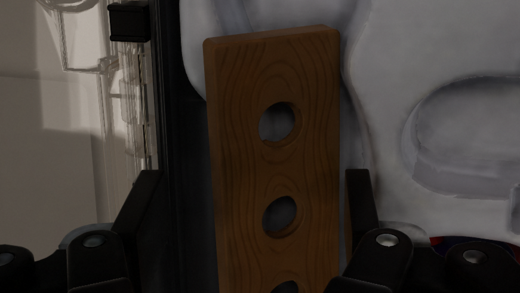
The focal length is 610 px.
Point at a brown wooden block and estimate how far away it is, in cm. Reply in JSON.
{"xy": [254, 272], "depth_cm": 19.0}
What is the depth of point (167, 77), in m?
0.191
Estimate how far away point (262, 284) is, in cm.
19.3
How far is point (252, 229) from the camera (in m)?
0.186
